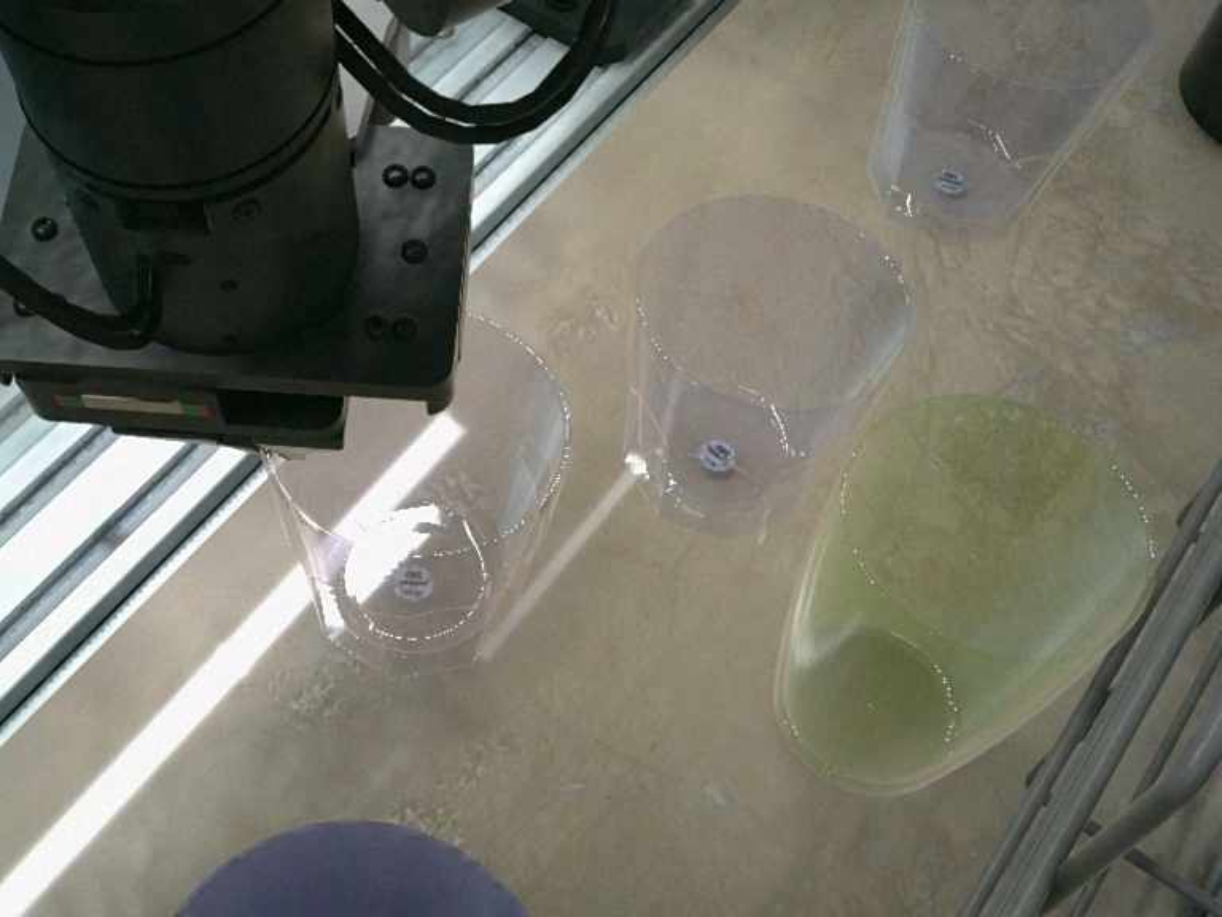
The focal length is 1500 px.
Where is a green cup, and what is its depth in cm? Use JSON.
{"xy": [902, 631], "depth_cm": 36.0}
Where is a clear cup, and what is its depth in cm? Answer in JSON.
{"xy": [740, 384], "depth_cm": 52.2}
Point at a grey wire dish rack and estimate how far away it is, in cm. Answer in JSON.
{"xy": [1108, 733], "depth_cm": 29.7}
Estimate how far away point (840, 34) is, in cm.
63.4
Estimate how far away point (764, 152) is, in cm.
59.6
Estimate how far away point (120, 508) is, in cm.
50.4
